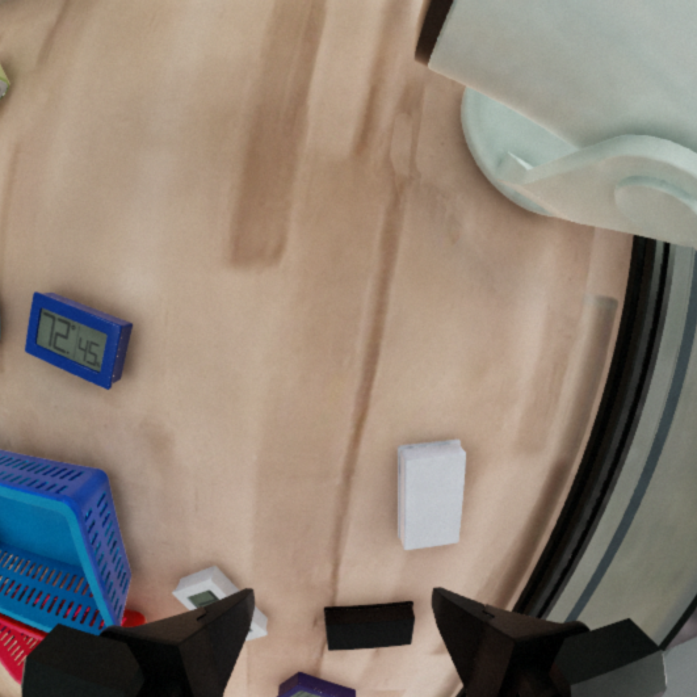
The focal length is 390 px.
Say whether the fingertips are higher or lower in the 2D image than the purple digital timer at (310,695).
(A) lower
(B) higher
B
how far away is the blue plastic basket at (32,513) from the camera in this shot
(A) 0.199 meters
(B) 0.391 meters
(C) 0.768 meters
A
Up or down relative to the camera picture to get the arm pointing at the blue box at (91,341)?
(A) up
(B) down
A
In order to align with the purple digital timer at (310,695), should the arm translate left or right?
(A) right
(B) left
B
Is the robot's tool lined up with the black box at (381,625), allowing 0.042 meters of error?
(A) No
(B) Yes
A
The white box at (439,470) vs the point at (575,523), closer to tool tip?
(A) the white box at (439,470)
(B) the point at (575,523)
A
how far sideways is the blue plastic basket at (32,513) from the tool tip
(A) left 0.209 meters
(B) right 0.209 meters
A
